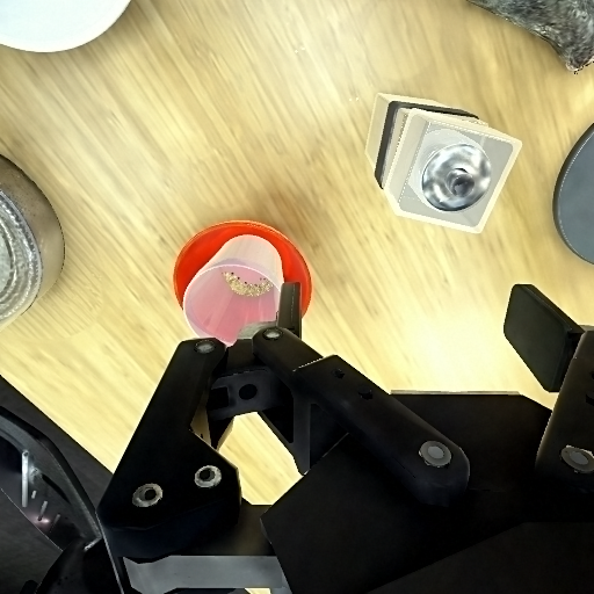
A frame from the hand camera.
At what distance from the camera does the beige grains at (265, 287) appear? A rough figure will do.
~39 cm.
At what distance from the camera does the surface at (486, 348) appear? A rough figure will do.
~43 cm.
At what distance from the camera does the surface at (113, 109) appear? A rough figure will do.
~33 cm.
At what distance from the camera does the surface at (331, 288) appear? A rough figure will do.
~40 cm.
